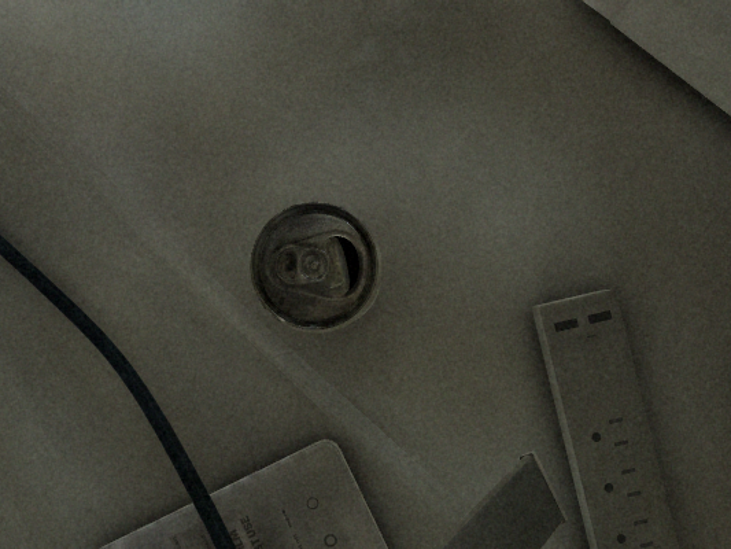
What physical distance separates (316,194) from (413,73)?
0.09m

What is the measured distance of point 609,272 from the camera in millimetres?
557

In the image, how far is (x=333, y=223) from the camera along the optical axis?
1.341 feet

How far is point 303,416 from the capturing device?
1.827 feet

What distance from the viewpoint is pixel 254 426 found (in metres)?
0.56

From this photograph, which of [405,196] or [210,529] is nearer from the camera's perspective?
[210,529]

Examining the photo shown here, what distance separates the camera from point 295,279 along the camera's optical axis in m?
0.40

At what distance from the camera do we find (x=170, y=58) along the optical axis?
1.854 feet

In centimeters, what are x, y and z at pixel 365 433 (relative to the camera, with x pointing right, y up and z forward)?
(0.0, -9.2, 55.6)

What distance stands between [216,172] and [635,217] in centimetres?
24.7

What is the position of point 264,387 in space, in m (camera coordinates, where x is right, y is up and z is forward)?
(-0.059, -0.066, 0.558)

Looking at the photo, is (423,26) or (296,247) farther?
(423,26)

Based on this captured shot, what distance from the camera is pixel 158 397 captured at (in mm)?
559

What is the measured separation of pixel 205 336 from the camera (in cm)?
55.9

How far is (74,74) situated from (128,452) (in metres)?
0.22

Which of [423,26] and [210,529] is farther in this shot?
[423,26]

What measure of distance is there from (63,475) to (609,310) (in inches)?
12.81

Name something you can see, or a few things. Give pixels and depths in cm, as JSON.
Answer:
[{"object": "silver can", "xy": [332, 246], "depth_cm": 40.8}, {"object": "black cable", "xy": [180, 453], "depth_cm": 46.2}]
